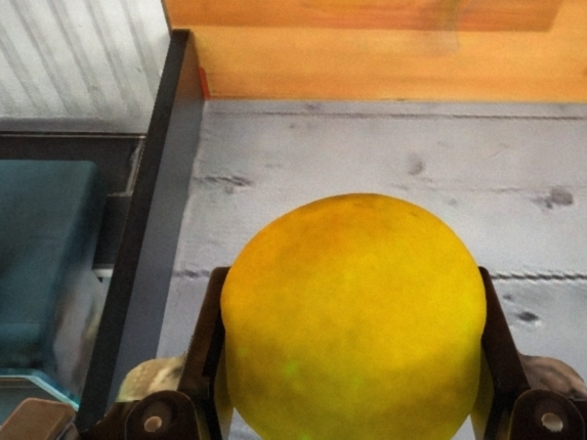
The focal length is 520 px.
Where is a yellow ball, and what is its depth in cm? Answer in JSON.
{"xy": [342, 283], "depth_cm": 9.7}
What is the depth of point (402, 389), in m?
0.095
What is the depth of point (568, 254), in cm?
26.0
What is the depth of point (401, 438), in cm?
9.9
